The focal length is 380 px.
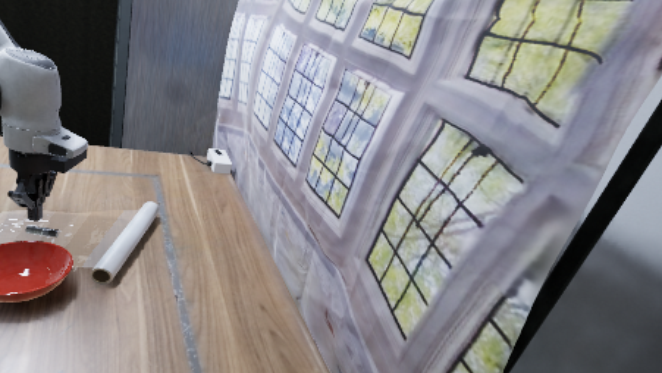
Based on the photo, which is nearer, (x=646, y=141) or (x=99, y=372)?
(x=646, y=141)

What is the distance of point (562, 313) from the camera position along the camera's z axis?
1.094 metres

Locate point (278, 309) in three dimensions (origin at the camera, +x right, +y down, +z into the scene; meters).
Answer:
(-0.123, 0.295, 0.917)

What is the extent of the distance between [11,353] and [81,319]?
0.111 metres

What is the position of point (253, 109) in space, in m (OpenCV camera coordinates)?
(-0.251, -0.256, 1.272)

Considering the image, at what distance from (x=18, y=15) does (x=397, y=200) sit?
2376 millimetres

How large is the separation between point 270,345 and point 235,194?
2.230 feet

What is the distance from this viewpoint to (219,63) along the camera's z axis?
2612 millimetres

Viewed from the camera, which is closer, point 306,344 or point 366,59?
point 366,59

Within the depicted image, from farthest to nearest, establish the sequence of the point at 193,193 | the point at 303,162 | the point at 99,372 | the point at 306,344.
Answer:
the point at 193,193 > the point at 303,162 > the point at 306,344 > the point at 99,372

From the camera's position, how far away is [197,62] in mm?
2553

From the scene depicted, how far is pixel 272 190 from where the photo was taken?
1.086 metres

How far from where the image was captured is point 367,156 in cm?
71.9

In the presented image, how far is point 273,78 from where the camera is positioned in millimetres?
1124

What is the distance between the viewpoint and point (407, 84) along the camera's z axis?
666 mm

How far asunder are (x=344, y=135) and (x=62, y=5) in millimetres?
2136

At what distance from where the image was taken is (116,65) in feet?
7.770
